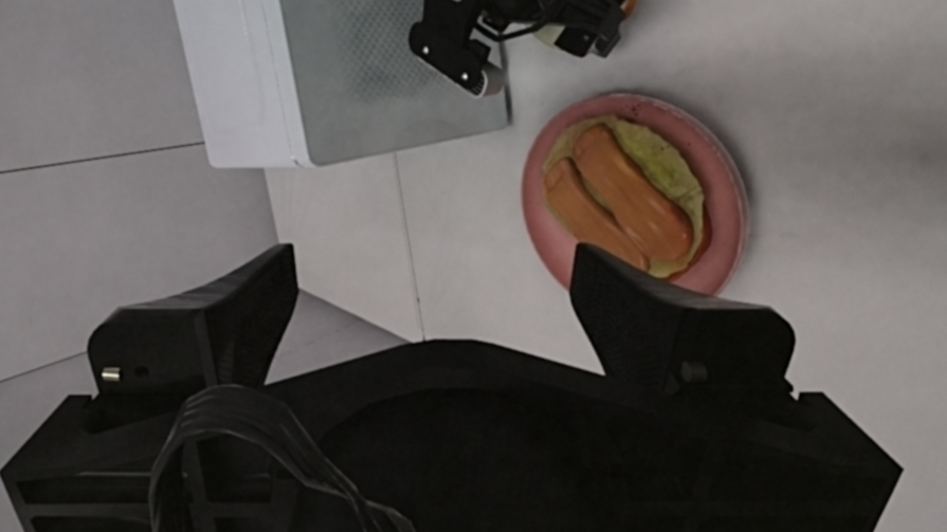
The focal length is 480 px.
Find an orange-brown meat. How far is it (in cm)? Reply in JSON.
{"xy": [641, 222], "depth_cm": 40.8}
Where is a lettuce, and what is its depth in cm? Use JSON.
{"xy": [659, 166], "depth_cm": 39.4}
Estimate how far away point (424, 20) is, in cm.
35.5
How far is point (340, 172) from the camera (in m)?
0.898
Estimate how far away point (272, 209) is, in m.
1.239
